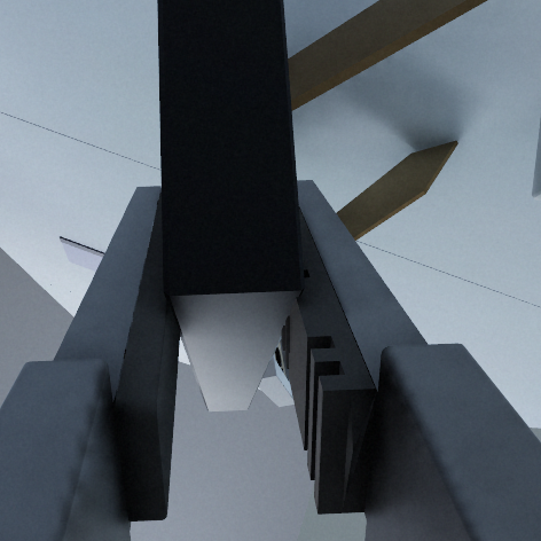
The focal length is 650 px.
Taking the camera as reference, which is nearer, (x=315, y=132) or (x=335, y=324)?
(x=335, y=324)

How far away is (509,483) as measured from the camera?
0.033 meters

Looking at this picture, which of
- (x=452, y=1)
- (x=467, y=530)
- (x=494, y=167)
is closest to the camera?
(x=467, y=530)

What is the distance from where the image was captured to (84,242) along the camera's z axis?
1054mm

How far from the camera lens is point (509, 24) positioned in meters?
0.299

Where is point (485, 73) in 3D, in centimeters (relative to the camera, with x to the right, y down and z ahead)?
(10.7, -9.8, 33.6)

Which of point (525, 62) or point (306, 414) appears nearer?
point (306, 414)

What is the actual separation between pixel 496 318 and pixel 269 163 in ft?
2.332

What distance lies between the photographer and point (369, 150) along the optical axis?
17.70 inches

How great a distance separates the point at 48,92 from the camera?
1.711 feet

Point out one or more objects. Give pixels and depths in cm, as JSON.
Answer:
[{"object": "pale lavender rectangular slab", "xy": [88, 261], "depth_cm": 120.0}]

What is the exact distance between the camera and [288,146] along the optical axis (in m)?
0.063

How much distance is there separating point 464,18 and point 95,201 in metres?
0.574

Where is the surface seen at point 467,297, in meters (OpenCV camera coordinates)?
(0.204, 0.029, 0.690)

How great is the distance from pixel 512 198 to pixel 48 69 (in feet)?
1.137

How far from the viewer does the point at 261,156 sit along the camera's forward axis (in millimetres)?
63

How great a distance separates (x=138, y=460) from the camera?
0.047 m

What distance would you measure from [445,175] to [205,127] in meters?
0.410
